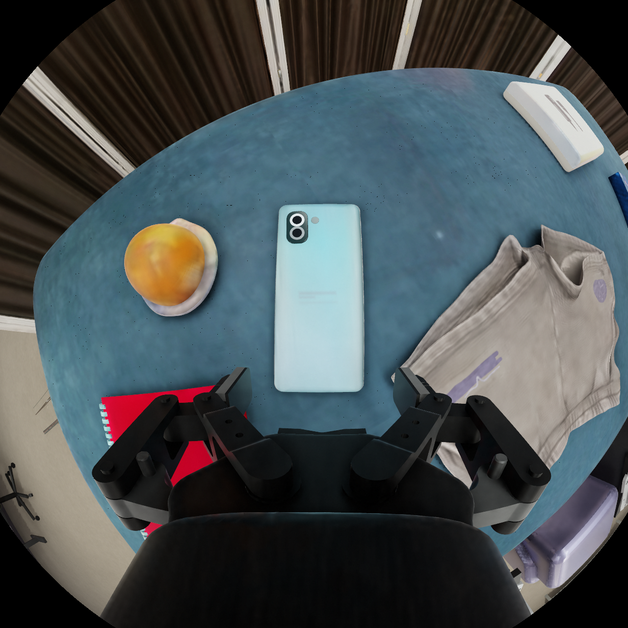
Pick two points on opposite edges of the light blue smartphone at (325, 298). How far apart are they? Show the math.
Actual size: about 7.1 cm
Edges: (275, 298), (363, 298)
Apparent size = 363 - 275 = 88 px
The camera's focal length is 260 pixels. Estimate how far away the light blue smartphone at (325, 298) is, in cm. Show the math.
Distance = focal length * actual size / apparent size = 260 * 7.1 / 88 = 21.0 cm
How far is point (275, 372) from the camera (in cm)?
20.1
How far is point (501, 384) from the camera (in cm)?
19.0
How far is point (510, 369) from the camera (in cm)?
19.1
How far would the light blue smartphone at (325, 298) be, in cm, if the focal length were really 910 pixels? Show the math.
Distance = focal length * actual size / apparent size = 910 * 7.1 / 88 = 73.4 cm
